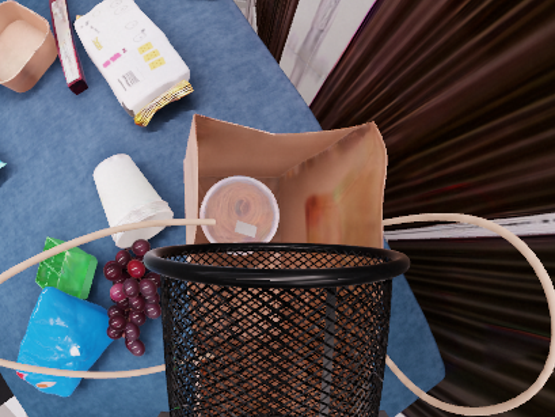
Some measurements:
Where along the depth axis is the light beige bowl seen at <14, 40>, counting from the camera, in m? 0.396 m.
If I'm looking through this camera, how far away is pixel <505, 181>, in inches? 19.4 in.
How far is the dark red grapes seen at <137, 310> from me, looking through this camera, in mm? 366 mm.
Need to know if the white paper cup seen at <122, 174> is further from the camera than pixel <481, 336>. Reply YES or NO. NO.
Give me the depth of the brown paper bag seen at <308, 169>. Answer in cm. 33.2 cm.
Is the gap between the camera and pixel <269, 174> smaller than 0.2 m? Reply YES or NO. NO.
